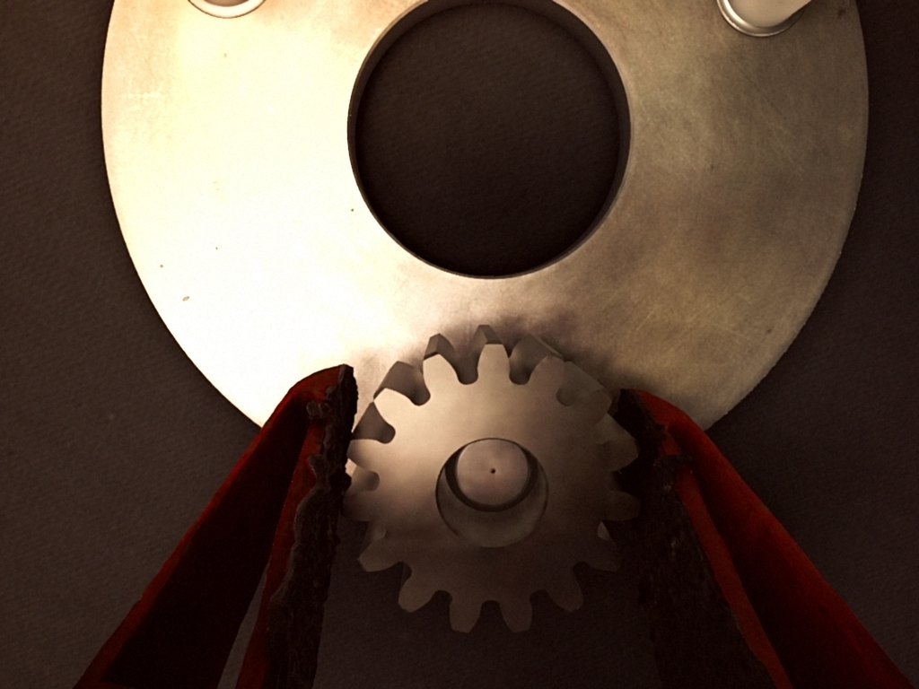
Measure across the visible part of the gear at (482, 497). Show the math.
True size ~ 4.4 cm
Endpoints: (401, 608), (578, 367)
Size in pixels = sqrt((578 - 401)**2 + (608 - 367)**2) = 299 px
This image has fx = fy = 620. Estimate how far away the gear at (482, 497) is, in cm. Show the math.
Depth = focal length * true size / size in pixels = 620 * 4.4 / 299 = 9.1 cm
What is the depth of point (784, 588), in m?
0.07
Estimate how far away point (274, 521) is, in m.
0.08
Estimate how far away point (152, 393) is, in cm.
12.4
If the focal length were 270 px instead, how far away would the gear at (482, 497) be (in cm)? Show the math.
Depth = focal length * true size / size in pixels = 270 * 4.4 / 299 = 4.0 cm
